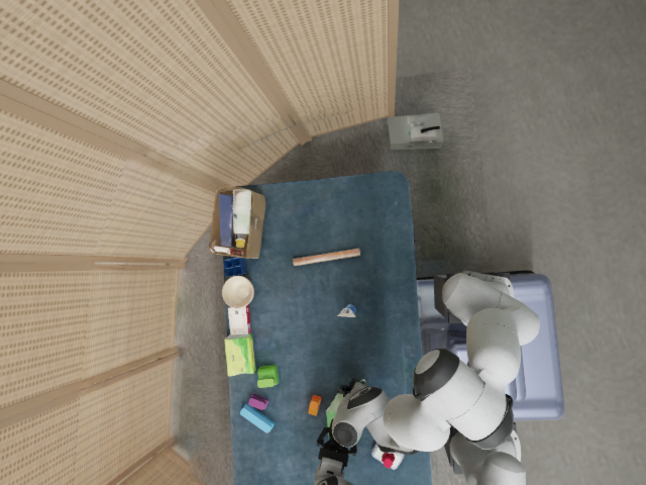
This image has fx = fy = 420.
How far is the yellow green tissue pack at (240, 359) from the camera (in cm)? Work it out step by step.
Physical size: about 13.6 cm
Edges: (238, 334), (242, 373)
Size in pixels = sqrt((242 - 238)^2 + (373 - 334)^2) = 39 px
Depth = focal length * physical size / size in pixels = 420 * 13.6 / 39 = 146.5 cm
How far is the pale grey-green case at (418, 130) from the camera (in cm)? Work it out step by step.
Physical size: about 27.2 cm
Edges: (387, 132), (442, 130)
Size in pixels = sqrt((442 - 387)^2 + (132 - 130)^2) = 55 px
Depth = focal length * physical size / size in pixels = 420 * 27.2 / 55 = 207.7 cm
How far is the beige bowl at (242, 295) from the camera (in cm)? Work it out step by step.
Physical size: about 11.7 cm
Edges: (238, 276), (238, 308)
Size in pixels = 308 - 276 = 32 px
Depth = focal length * physical size / size in pixels = 420 * 11.7 / 32 = 153.6 cm
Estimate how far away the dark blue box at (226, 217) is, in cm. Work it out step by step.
Physical size: about 17.7 cm
Edges: (226, 195), (228, 246)
Size in pixels = sqrt((228 - 226)^2 + (246 - 195)^2) = 51 px
Depth = focal length * physical size / size in pixels = 420 * 17.7 / 51 = 145.8 cm
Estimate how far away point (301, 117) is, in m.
2.00
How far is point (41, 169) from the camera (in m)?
1.16
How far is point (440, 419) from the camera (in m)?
0.84
